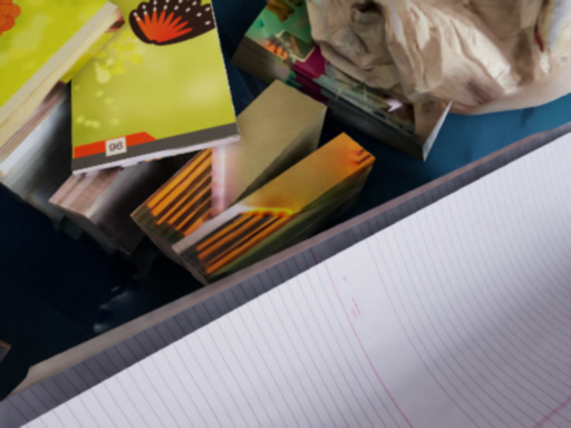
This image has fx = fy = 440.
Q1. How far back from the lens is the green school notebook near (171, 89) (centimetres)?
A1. 47.7

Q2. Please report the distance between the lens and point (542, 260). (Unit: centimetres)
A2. 39.7

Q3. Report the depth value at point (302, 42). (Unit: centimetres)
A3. 65.1

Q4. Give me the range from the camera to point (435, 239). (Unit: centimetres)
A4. 36.4

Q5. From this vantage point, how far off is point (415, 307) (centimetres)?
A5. 36.1

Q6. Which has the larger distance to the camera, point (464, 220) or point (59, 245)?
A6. point (59, 245)

